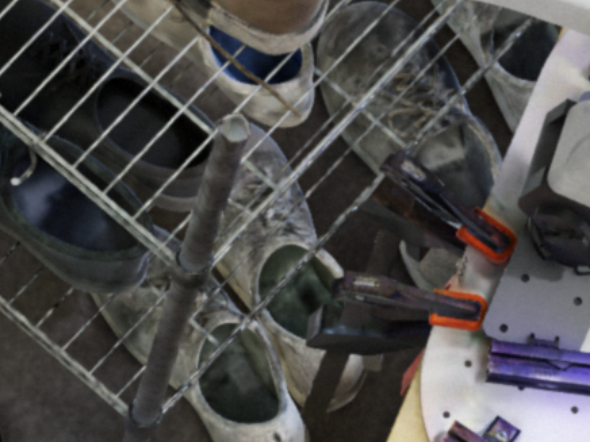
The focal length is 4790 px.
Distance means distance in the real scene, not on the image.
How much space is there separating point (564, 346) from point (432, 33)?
40.8 centimetres

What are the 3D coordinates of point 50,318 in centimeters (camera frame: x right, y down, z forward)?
(-21.1, 8.4, 413.8)

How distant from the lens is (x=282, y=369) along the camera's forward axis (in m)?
4.07

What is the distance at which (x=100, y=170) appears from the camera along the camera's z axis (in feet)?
12.93

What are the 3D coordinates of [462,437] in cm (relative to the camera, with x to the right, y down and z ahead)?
(11.5, 14.9, 329.4)

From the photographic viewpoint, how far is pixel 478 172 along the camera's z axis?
4.18 m

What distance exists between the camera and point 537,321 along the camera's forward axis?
332.9cm

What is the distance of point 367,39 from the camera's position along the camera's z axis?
4.18 metres

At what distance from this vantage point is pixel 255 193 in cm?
410.3

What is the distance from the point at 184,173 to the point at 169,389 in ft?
0.88

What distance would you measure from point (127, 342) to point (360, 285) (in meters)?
0.83

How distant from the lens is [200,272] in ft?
11.65

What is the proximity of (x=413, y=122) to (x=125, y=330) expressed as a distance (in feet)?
1.00

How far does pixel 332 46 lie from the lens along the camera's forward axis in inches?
165.09
